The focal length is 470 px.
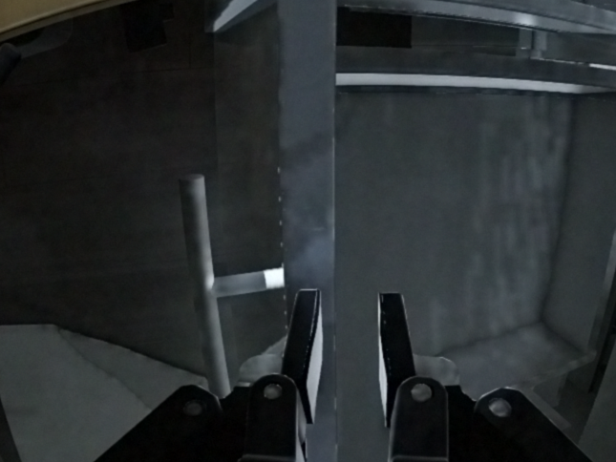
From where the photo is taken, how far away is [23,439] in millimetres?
1009

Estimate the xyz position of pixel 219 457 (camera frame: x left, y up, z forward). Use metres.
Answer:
(0.024, -0.058, 0.110)

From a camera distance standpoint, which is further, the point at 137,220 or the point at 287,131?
the point at 137,220

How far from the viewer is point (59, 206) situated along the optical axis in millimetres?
873

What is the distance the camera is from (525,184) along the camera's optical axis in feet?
1.369

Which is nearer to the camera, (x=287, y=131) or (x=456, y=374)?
(x=456, y=374)

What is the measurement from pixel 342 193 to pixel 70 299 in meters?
0.817

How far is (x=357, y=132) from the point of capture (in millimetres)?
353

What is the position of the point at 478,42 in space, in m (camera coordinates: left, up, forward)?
(-0.187, 0.211, 0.470)

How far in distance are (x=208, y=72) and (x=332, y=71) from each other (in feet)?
2.636

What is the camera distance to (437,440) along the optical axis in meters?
0.091

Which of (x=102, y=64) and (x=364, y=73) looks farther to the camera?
(x=102, y=64)

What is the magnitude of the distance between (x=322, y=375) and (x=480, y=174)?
28.7 centimetres

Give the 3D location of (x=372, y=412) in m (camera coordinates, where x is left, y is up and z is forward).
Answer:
(-0.064, -0.189, 0.460)

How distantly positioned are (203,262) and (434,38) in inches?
19.55

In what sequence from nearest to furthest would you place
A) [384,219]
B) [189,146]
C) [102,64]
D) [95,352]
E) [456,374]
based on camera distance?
1. [456,374]
2. [384,219]
3. [102,64]
4. [189,146]
5. [95,352]

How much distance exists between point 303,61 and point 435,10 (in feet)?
0.745

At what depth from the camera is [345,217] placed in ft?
1.229

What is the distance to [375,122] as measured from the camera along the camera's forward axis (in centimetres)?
35.4

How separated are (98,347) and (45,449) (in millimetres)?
392

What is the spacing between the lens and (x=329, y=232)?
0.156 m

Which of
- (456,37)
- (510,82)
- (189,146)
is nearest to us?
(510,82)

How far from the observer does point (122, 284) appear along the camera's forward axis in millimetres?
967
